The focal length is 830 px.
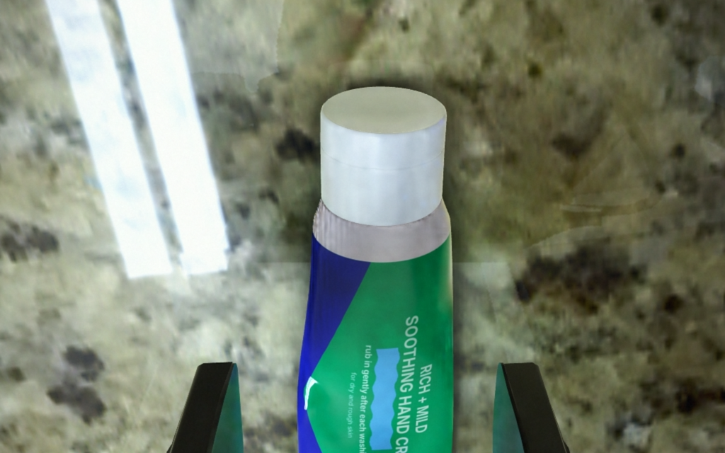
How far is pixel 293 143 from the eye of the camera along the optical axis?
170mm

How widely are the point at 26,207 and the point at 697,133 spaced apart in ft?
0.462

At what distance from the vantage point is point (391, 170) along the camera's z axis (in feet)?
0.471

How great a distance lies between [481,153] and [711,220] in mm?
52

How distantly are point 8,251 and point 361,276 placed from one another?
81 millimetres

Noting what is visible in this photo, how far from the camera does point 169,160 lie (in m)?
0.172

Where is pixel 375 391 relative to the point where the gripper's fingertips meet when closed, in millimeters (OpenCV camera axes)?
(2, 3, 25)

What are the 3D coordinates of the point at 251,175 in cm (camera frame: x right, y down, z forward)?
(-2.3, -1.1, 17.3)

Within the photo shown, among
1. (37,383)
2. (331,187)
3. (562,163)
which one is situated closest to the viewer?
(331,187)

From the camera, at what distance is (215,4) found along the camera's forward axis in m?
0.159

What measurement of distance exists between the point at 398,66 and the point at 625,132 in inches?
1.91

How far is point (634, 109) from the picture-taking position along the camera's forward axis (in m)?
0.167

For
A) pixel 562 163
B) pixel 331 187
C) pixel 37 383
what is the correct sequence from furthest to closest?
pixel 37 383, pixel 562 163, pixel 331 187

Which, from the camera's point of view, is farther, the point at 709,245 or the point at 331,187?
the point at 709,245

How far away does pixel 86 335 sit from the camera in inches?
7.46

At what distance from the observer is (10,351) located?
19.1cm

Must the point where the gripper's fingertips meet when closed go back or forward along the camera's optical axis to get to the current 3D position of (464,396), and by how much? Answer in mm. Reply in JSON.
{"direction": "forward", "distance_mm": 48}

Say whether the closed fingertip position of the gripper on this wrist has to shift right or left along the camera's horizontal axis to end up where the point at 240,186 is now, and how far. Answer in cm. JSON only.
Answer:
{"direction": "left", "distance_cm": 2.7}

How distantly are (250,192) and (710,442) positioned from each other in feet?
0.415

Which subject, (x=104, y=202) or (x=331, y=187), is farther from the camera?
(x=104, y=202)

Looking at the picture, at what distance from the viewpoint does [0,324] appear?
188mm

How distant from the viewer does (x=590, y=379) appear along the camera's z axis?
0.194m

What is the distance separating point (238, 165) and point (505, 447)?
0.079 m

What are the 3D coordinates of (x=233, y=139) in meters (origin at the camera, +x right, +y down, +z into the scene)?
(-0.027, -0.018, 0.170)

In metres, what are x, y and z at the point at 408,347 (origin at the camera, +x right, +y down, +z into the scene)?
(0.009, 0.024, 0.166)

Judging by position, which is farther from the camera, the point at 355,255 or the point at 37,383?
the point at 37,383

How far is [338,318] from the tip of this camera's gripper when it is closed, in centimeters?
2.1
